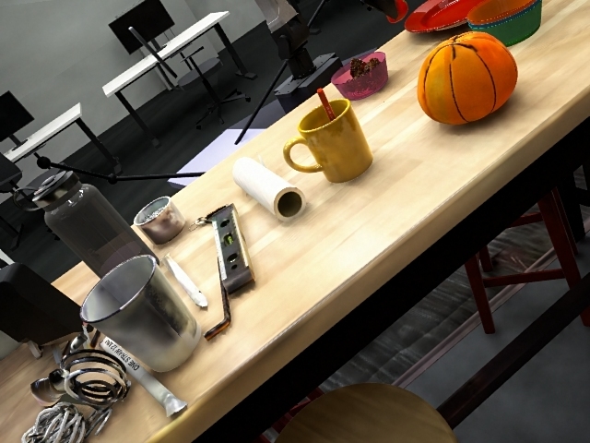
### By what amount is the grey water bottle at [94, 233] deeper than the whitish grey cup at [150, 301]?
Around 18.7 cm.

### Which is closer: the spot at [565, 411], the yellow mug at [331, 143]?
The yellow mug at [331, 143].

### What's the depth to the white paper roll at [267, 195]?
Around 70.7 cm.

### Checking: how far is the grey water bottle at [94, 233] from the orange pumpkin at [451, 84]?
Around 55.9 cm.

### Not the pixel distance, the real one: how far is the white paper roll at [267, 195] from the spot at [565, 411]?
Around 107.3 cm.

